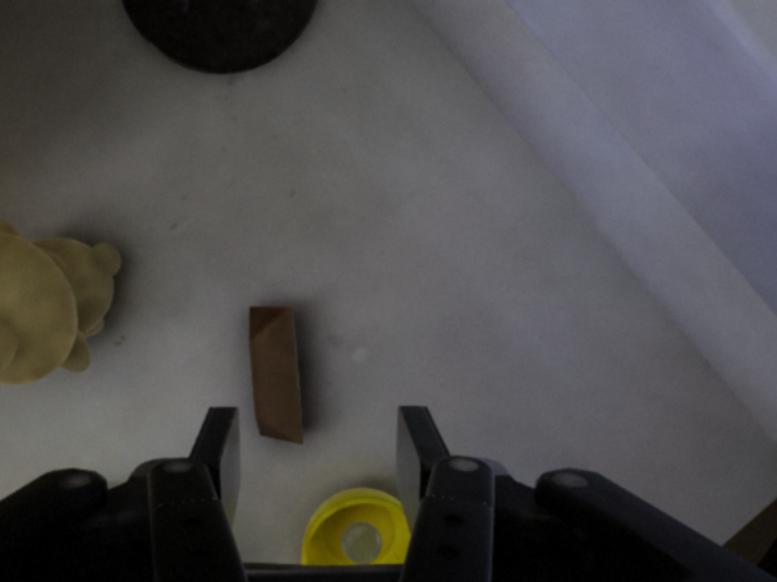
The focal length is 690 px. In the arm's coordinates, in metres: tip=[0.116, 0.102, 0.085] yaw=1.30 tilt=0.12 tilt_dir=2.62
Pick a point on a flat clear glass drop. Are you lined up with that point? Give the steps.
Flat clear glass drop: pixel (355, 541)
Spot straight below the gripper: (308, 350)
Error right in the image ≈ 0.022 m
Error up in the image ≈ -0.090 m
Image right, in the arm's axes = (cos(yaw), sin(yaw)) = (cos(1.30), sin(1.30)) = (0.267, 0.964)
Image up, in the arm's axes = (-sin(yaw), cos(yaw)) = (-0.964, 0.267)
Move = error right × image right + error up × image up = 0.022 × (0.267, 0.964) + (-0.090) × (-0.964, 0.267) = (0.093, -0.003) m
Target = tip + move = (0.116, 0.102) + (0.093, -0.003) = (0.209, 0.099) m
Length of the move = √(0.093² + (-0.003)²) = 0.093 m
Lined up (within 0.02 m)? 0.093 ≥ 0.02, so no
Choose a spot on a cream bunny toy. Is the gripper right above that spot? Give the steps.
Cream bunny toy: pixel (18, 322)
Spot straight below the gripper: (308, 350)
Error right in the image ≈ -0.103 m
Error up in the image ≈ 0.024 m
Image right, in the arm's axes = (cos(yaw), sin(yaw)) = (cos(1.30), sin(1.30)) = (0.267, 0.964)
Image up, in the arm's axes = (-sin(yaw), cos(yaw)) = (-0.964, 0.267)
Move = error right × image right + error up × image up = -0.103 × (0.267, 0.964) + 0.024 × (-0.964, 0.267) = (-0.051, -0.093) m
Target = tip + move = (0.116, 0.102) + (-0.051, -0.093) = (0.065, 0.009) m
Length of the move = √((-0.051)² + (-0.093)²) = 0.106 m
Lined up (within 0.02 m)? 0.106 ≥ 0.02, so no
